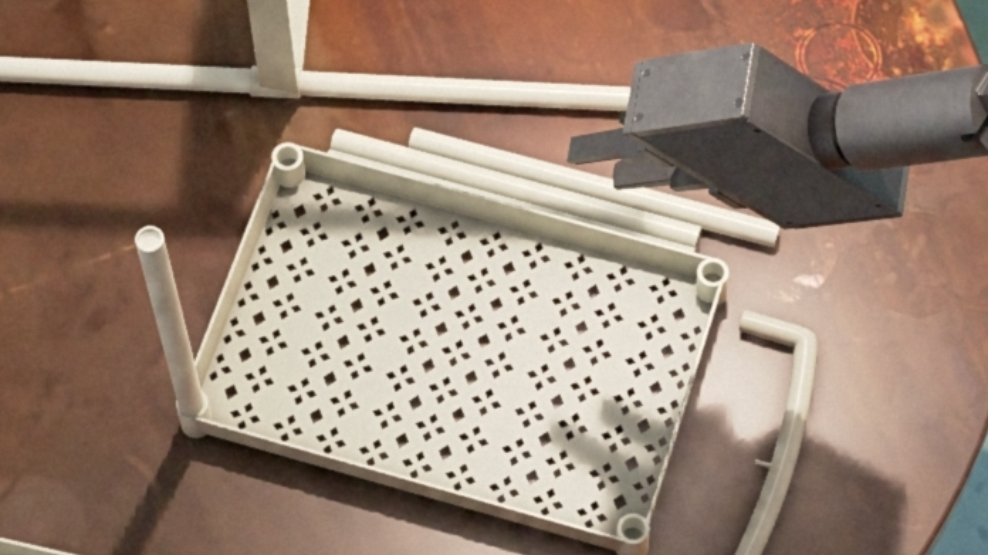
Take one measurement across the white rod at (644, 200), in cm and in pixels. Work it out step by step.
Real size ≈ 24.5 cm
Endpoints: (410, 139), (777, 236)
Apparent size = √((777 - 410)² + (236 - 139)²) = 380 px
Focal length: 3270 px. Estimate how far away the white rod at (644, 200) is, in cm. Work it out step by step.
Distance = focal length · real size / apparent size = 3270 · 24.5 / 380 = 210.8 cm
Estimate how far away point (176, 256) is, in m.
2.09
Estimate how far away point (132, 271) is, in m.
2.08
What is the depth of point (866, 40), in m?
2.16
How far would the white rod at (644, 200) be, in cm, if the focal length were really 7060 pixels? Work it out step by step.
Distance = focal length · real size / apparent size = 7060 · 24.5 / 380 = 455.2 cm
